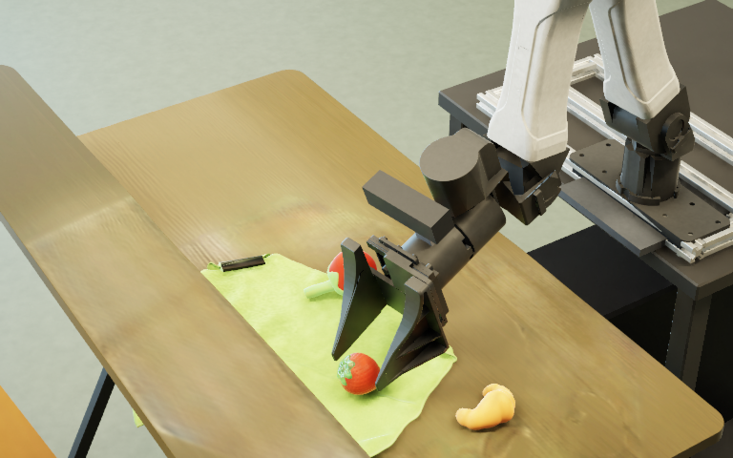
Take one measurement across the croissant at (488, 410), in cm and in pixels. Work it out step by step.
Physical size ≈ 5.5 cm
Opposite edges: (468, 427), (511, 392)
Size in the image = √((511 - 468)² + (427 - 392)²) = 55 px
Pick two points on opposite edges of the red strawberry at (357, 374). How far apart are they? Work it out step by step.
Physical size ≈ 4.0 cm
Opposite edges: (353, 394), (362, 353)
Size in the image = √((362 - 353)² + (394 - 353)²) = 42 px
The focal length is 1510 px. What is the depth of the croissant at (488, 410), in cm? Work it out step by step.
Depth = focal length · physical size / size in the image = 1510 · 5.5 / 55 = 151.0 cm
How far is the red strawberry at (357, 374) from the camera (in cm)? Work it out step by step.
Depth = focal length · physical size / size in the image = 1510 · 4.0 / 42 = 143.8 cm
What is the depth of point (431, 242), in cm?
143.6
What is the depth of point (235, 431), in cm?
124.5
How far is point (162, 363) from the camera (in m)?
1.313
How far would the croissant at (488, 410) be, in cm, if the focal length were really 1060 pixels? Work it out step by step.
Depth = focal length · physical size / size in the image = 1060 · 5.5 / 55 = 106.0 cm
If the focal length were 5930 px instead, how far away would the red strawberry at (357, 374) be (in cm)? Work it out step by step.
Depth = focal length · physical size / size in the image = 5930 · 4.0 / 42 = 564.8 cm
